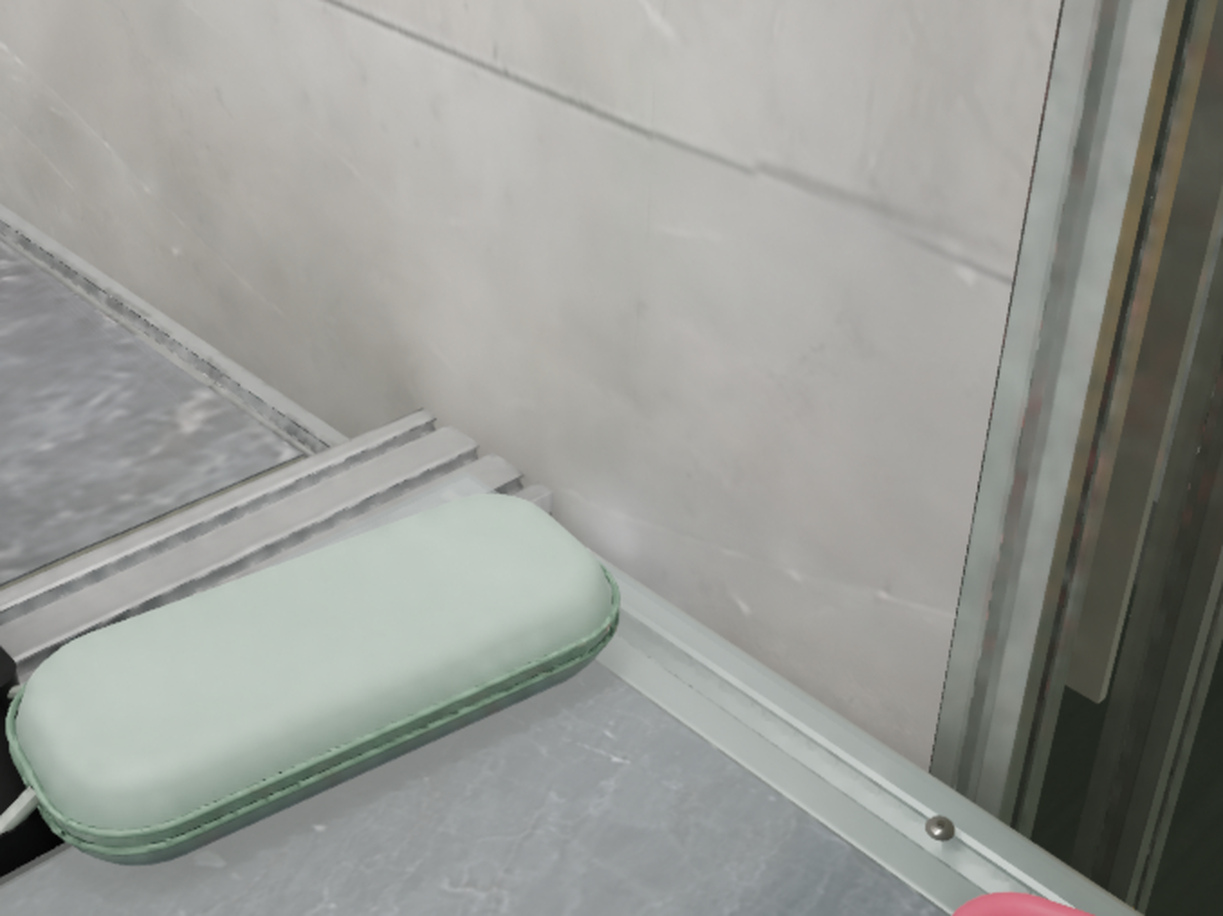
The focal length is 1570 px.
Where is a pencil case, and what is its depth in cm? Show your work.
Position in the image: (408, 615)
Endpoints: (25, 784), (609, 572)
Apparent size = sqrt((609 - 25)^2 + (784 - 572)^2) = 621 px
Actual size ≈ 19.5 cm
Distance from the camera = focal length * actual size / apparent size = 1570 * 19.5 / 621 = 49.3 cm
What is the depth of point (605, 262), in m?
0.589
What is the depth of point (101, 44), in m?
0.815
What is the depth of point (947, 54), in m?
0.450
